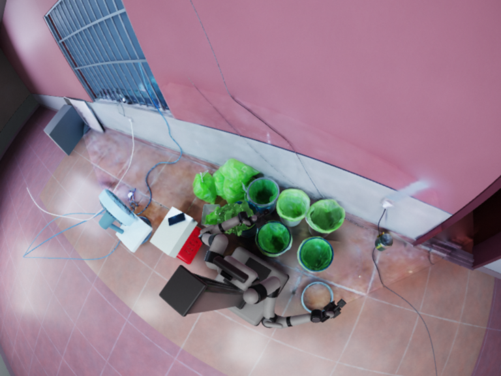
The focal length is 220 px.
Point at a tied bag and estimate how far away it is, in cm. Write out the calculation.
Pixel: (242, 176)
Edge pixels: (224, 163), (249, 179)
Apparent size = sqrt((249 - 224)**2 + (179 - 163)**2) = 30 px
Real size ~ 26.8 cm
Depth = focal length * real size / apparent size = 220 * 26.8 / 30 = 196.5 cm
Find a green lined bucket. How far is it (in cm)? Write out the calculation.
Pixel: (274, 234)
Edge pixels: (259, 249), (288, 228)
Apparent size = sqrt((288 - 259)**2 + (249 - 228)**2) = 36 px
Real size ~ 26.8 cm
Depth = focal length * real size / apparent size = 220 * 26.8 / 36 = 163.8 cm
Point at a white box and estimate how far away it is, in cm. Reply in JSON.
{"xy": [160, 239], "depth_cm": 160.3}
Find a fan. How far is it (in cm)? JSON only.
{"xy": [138, 228], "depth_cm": 183.3}
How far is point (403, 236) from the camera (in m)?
1.574
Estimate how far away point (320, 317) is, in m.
0.980
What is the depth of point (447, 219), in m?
1.118
